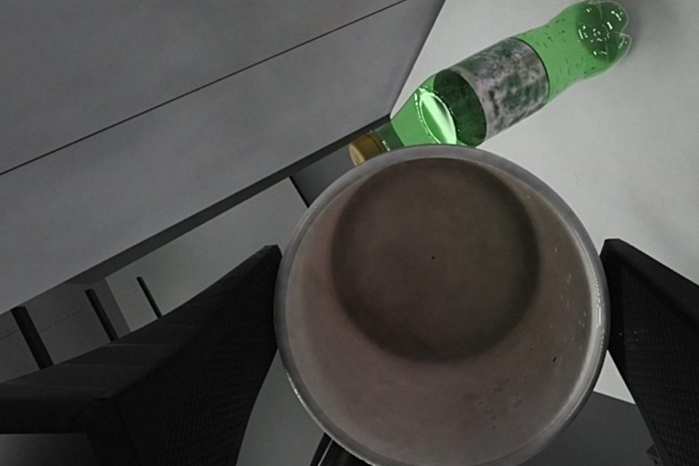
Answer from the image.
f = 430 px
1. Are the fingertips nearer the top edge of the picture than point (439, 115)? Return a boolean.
False
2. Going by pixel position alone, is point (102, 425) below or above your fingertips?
Below
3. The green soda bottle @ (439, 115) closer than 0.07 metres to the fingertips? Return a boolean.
False
